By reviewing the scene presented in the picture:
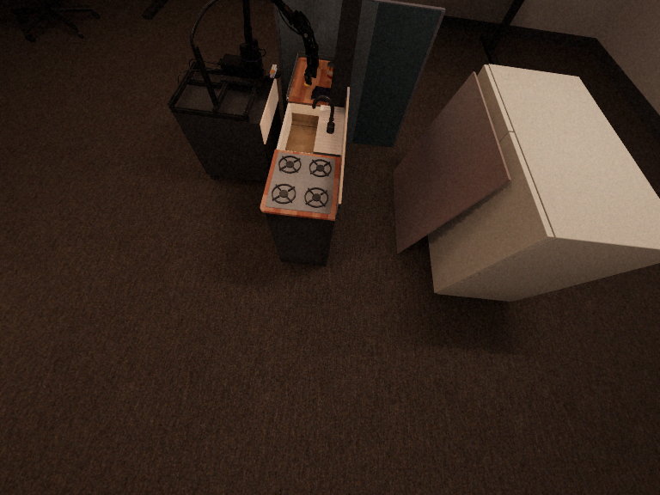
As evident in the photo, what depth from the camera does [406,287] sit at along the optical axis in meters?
1.315

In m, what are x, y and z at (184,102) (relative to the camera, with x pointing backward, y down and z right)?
(-1.114, -0.705, -0.709)

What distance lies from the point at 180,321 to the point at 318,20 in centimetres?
168.2

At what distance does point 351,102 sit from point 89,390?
204.9cm

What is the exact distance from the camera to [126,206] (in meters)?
1.391

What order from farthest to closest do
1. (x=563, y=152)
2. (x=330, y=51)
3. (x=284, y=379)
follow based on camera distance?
(x=330, y=51), (x=284, y=379), (x=563, y=152)

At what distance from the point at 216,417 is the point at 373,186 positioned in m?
1.548

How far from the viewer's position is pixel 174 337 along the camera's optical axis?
1.112 m

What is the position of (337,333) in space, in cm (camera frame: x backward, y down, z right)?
(-117.9, 44.5, 3.8)

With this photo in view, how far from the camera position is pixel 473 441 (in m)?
1.031

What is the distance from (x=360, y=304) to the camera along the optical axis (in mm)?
1252

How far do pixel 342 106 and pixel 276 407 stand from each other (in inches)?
56.91

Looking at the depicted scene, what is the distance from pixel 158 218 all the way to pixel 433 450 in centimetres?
186.4

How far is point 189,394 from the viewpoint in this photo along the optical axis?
1.021 metres

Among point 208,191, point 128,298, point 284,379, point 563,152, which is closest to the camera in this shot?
point 563,152

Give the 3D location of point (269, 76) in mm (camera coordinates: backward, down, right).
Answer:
(-1226, -914, -324)

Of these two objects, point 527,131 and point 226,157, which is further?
point 226,157

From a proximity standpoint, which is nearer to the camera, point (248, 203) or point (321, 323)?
point (321, 323)

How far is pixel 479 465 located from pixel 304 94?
1.885 m

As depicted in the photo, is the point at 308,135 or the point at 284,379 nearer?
the point at 284,379

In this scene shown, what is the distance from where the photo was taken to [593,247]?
2.268 feet

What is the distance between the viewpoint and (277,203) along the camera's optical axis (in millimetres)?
853

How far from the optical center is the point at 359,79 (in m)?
1.395
